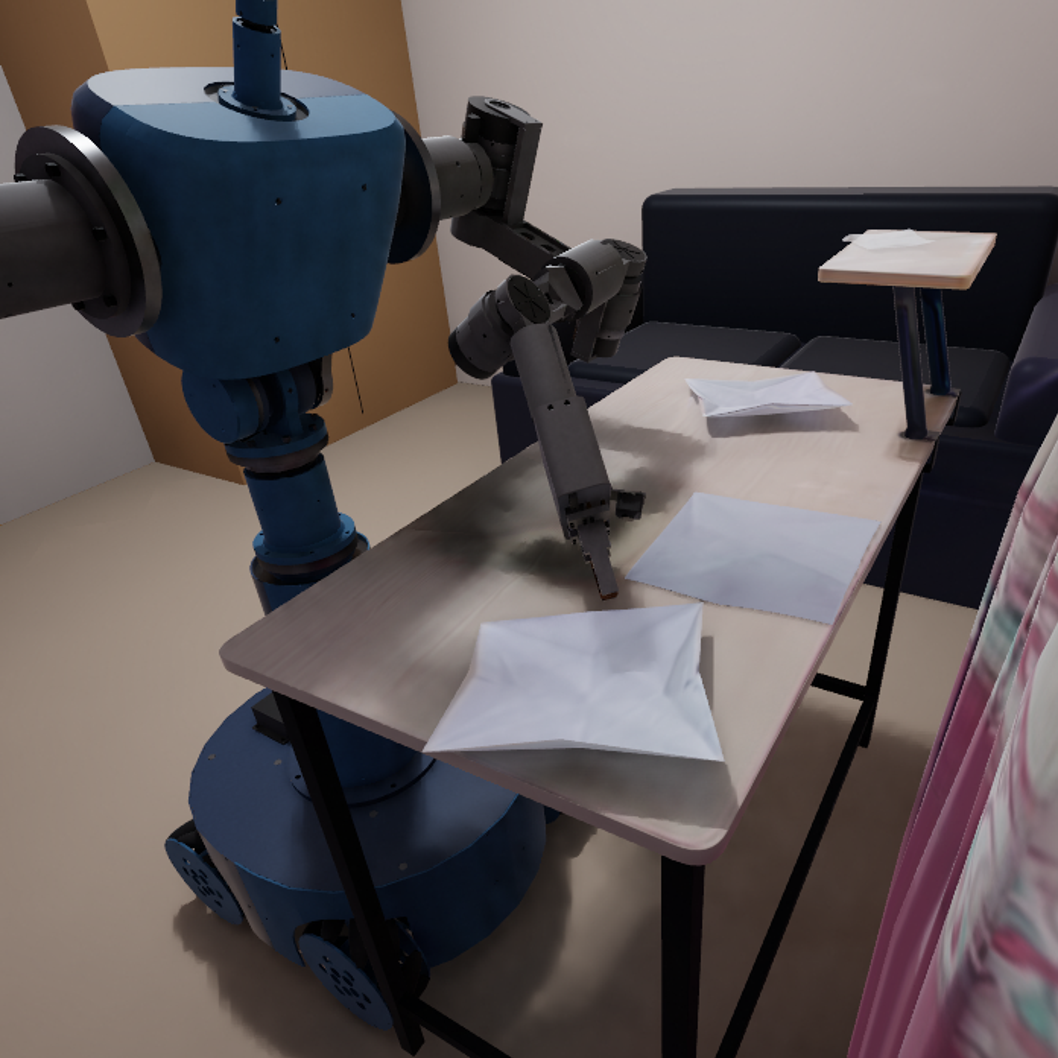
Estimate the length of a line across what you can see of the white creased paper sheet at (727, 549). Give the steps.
Actual size ≈ 20.6 cm
Edge pixels: (658, 537), (855, 572)
Size in the image = √((855 - 658)² + (572 - 537)²) = 200 px
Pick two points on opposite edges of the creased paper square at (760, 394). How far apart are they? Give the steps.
Actual size ≈ 19.5 cm
Edge pixels: (699, 398), (832, 390)
Size in the image = √((832 - 699)² + (398 - 390)²) = 133 px
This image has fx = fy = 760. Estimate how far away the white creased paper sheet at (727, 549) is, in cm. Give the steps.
Depth = focal length × actual size / size in the image = 760 × 20.6 / 200 = 78.3 cm
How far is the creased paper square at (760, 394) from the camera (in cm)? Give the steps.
Depth = focal length × actual size / size in the image = 760 × 19.5 / 133 = 111.4 cm
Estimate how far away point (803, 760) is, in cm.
153.4
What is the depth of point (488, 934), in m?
1.194
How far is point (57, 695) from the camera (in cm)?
185.1
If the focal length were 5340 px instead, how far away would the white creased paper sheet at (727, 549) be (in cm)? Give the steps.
Depth = focal length × actual size / size in the image = 5340 × 20.6 / 200 = 550.0 cm
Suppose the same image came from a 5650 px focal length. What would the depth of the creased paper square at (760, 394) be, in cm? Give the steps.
Depth = focal length × actual size / size in the image = 5650 × 19.5 / 133 = 828.4 cm
